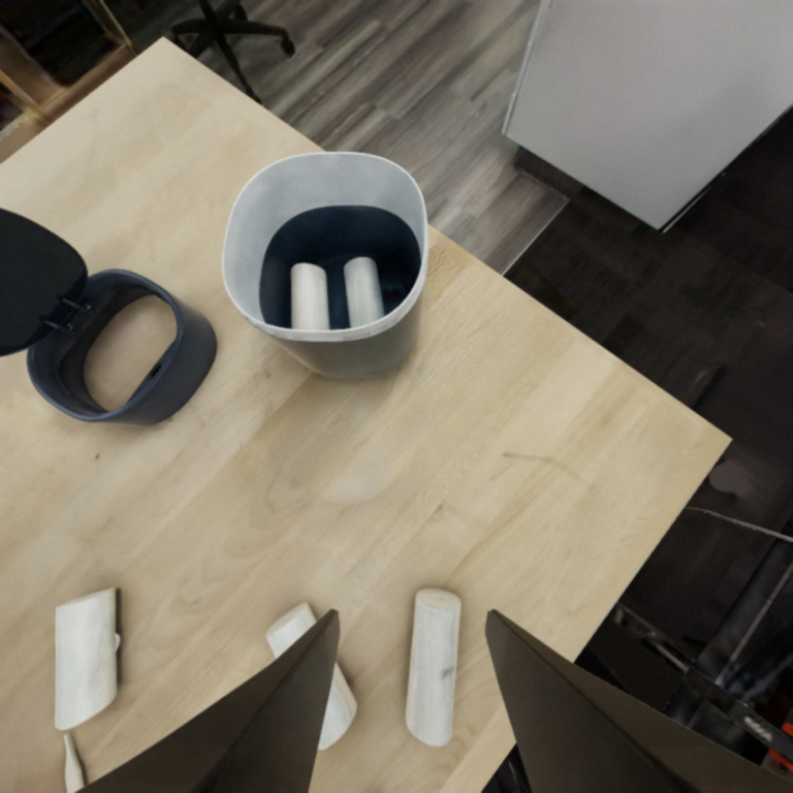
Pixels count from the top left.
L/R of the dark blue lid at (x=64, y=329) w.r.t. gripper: left
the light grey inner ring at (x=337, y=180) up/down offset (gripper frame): 18.8 cm up
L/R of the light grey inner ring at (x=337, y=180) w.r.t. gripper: left
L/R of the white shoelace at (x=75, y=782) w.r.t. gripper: left
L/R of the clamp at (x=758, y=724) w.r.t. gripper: right
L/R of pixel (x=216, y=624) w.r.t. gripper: left
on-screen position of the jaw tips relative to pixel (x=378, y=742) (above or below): above
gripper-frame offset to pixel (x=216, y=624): 15.7 cm left, 15.2 cm down and 9.0 cm forward
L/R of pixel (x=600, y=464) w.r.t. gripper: right
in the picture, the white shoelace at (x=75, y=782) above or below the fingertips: below
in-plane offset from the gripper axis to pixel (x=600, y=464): 17.1 cm right and 3.0 cm down
